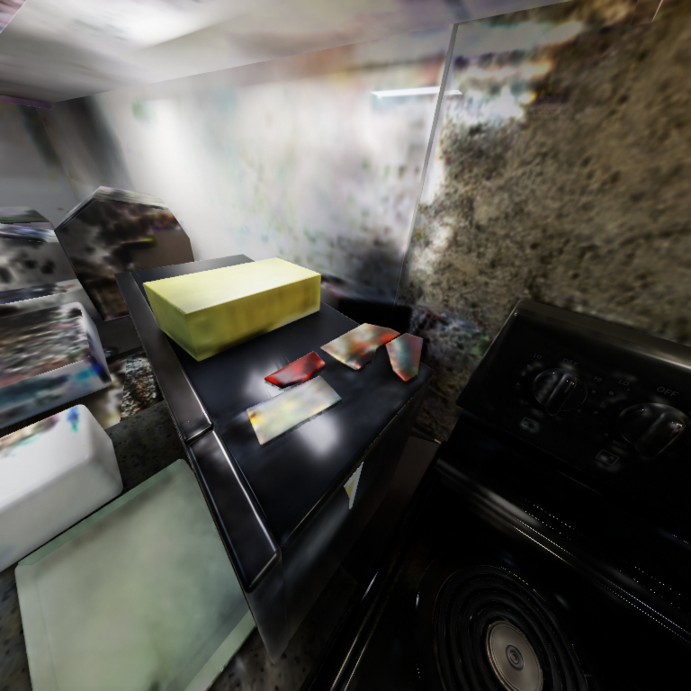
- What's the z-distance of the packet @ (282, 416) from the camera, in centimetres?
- 20.3 cm or so.
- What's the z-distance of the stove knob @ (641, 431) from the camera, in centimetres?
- 23.6 cm or so.
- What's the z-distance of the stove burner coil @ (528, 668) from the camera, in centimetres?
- 25.2 cm or so.
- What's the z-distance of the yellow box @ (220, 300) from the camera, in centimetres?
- 24.6 cm or so.
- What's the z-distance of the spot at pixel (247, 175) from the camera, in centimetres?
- 57.1 cm or so.
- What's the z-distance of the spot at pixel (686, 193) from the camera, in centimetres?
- 23.7 cm or so.
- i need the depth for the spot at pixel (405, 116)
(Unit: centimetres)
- That's 34.2 cm.
